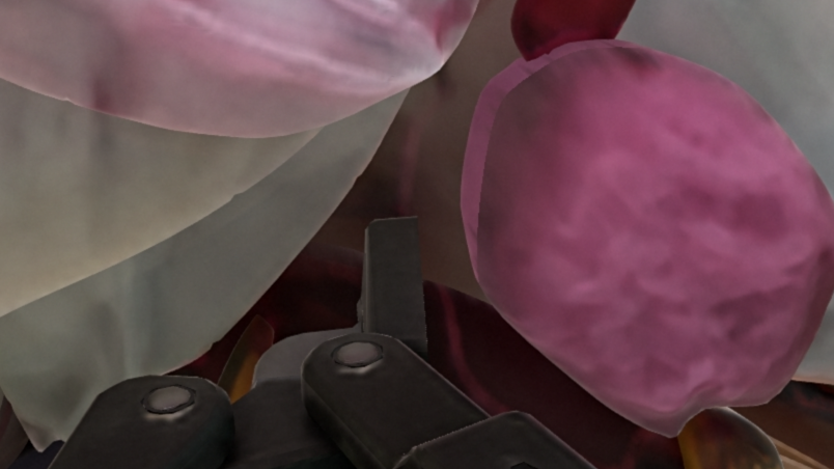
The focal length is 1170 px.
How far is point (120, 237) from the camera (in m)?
0.148
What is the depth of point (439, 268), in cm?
23.6
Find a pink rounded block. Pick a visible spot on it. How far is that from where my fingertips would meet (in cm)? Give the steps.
Where the fingertips would meet: pixel (640, 249), depth ≈ 17.0 cm
Pink rounded block: pixel (630, 280), depth ≈ 15.4 cm
Forward = object depth − fingertip depth = 15.4 − 17.0 = -1.6 cm
Right of the fingertips ≈ -0.4 cm
Down from the fingertips ≈ 0.3 cm
Straight-line distance = √(forward² + right² + down²) = √((-1.6)² + (-0.4)² + 0.3²) = 1.7 cm
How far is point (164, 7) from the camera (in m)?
0.114
